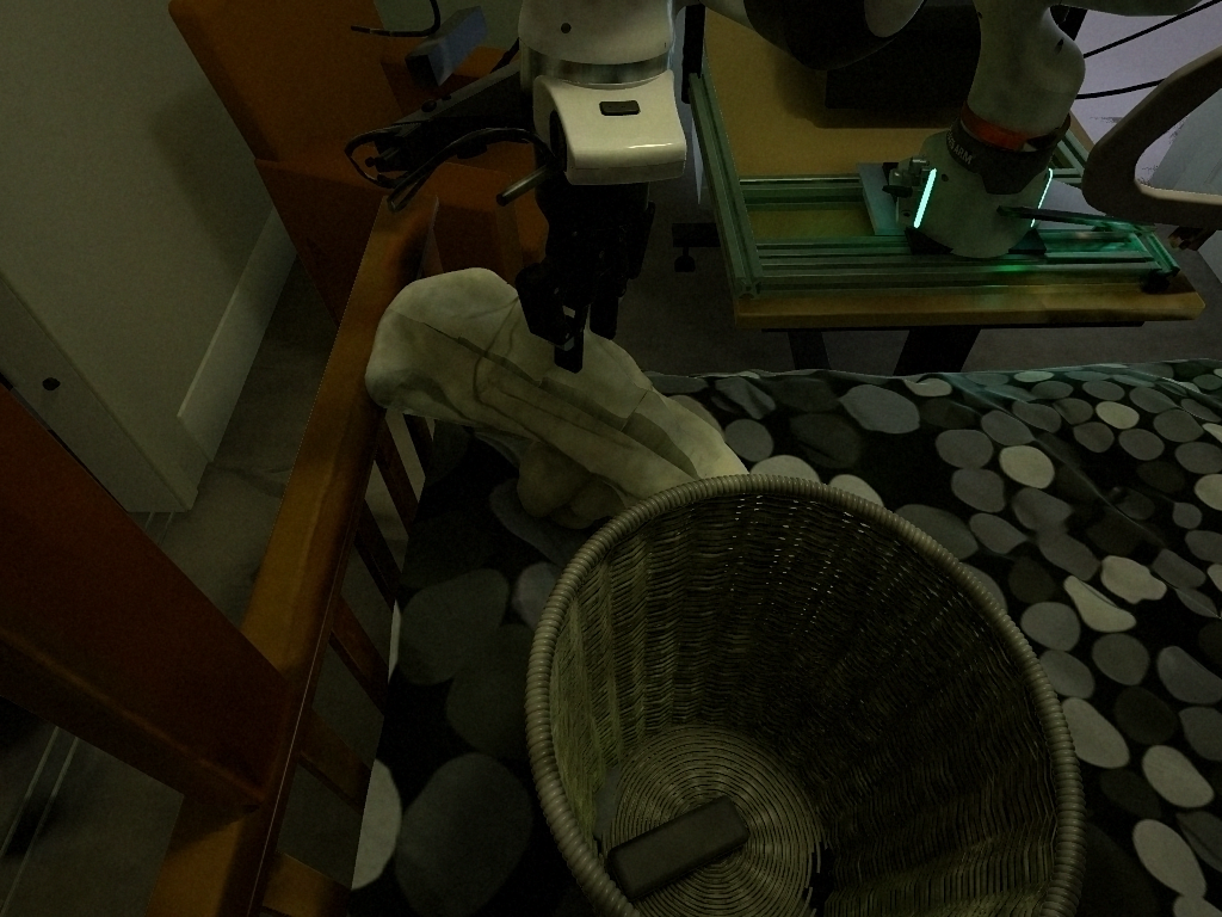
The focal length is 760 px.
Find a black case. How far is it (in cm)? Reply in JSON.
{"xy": [705, 843], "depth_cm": 55.7}
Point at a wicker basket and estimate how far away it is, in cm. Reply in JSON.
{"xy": [608, 590], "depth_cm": 47.1}
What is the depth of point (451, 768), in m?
0.568
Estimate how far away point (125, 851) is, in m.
1.295
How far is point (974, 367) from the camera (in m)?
1.953
